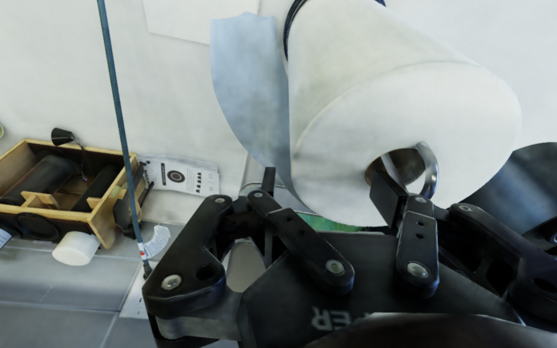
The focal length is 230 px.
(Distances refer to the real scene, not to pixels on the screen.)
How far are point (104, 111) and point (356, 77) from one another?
56.5cm

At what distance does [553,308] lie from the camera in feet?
0.228

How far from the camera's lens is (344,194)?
0.180 meters

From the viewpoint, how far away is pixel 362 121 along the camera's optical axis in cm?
13.4

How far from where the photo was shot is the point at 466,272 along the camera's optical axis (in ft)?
0.356

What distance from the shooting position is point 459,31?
379 millimetres

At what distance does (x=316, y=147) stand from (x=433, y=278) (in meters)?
0.095

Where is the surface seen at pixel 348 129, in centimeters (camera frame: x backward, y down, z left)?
(-13.8, -2.7, -4.2)

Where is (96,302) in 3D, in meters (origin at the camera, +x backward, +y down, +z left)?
(-0.478, 0.257, 0.365)

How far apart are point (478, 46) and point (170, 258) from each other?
551 mm

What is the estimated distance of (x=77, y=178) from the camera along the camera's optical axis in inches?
24.27

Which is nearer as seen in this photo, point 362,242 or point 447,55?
point 362,242

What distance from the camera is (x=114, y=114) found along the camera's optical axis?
506 mm

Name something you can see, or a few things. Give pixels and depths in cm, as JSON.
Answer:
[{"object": "printed paper", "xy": [163, 176], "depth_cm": 62.6}, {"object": "short white cylinder", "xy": [67, 251], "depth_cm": 44.7}, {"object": "cord", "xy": [132, 202], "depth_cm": 42.3}]

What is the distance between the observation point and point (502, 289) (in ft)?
0.312

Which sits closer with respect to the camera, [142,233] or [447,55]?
[447,55]

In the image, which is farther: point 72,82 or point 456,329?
point 72,82
